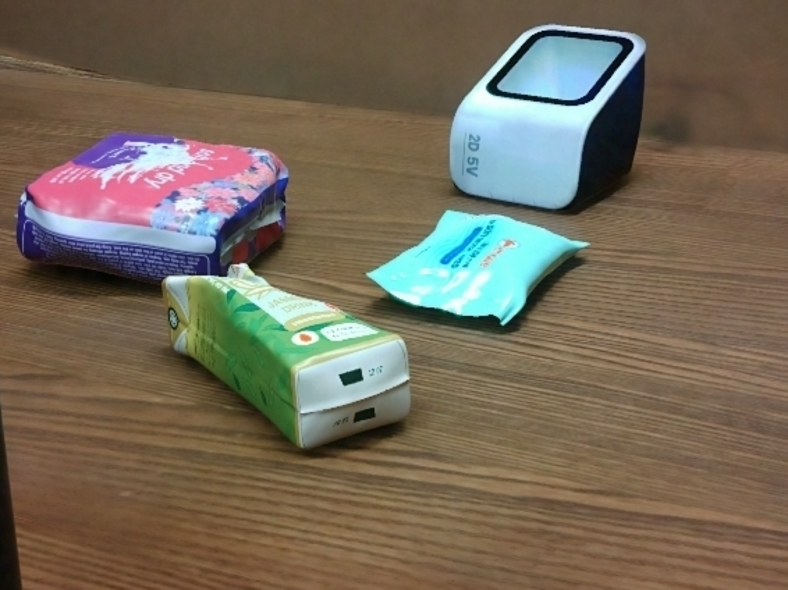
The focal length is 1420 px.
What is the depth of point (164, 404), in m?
0.61
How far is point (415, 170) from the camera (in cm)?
95.5
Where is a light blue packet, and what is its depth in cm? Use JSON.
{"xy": [487, 281], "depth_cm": 69.7}
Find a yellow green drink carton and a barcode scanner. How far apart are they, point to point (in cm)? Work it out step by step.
Yellow green drink carton: pixel (272, 338), depth ≈ 57.0 cm
Barcode scanner: pixel (593, 89), depth ≈ 86.8 cm
Difference in the image plane ≈ 23.6 cm
Depth difference = 86.8 - 57.0 = 29.8 cm
Total distance = sqrt(difference in the image plane^2 + depth difference^2) = sqrt(23.6^2 + 29.8^2) = 38.0 cm
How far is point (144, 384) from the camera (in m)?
0.63
